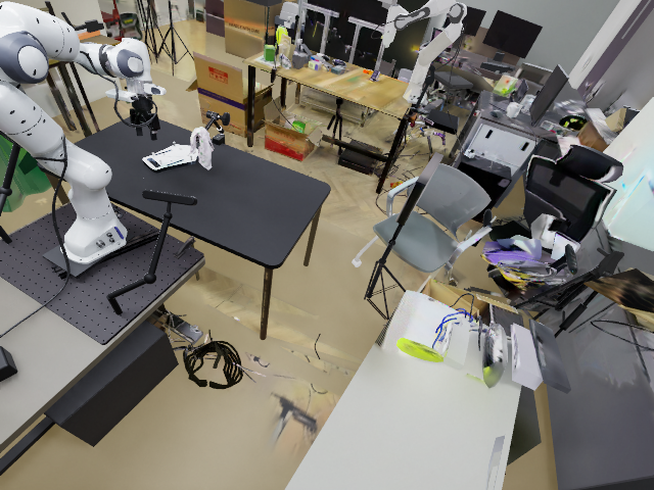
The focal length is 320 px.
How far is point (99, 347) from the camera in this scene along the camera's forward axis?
104.2 centimetres

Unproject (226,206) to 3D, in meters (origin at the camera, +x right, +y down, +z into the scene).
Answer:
(-0.490, -0.186, 1.570)

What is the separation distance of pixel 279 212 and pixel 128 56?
827 millimetres

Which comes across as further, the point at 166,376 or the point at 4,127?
the point at 166,376

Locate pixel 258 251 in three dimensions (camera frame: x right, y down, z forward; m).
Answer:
(-0.303, 0.029, 1.416)

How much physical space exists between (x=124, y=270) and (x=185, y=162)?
716mm

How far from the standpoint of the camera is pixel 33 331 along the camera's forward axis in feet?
3.42

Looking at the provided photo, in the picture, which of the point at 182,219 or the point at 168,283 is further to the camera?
the point at 182,219

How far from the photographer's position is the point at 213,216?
1509 mm

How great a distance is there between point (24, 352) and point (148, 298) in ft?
1.19

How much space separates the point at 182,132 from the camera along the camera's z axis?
193.4 centimetres

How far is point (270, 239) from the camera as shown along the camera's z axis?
1.48 meters

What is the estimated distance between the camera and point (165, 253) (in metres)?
1.32

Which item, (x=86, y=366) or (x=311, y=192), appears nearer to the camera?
(x=86, y=366)

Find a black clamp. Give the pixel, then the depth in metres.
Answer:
(217, 138), 1.891 metres

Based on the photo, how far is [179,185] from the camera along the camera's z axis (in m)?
1.61

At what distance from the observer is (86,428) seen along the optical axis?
1316 millimetres

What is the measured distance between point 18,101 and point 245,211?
34.37 inches
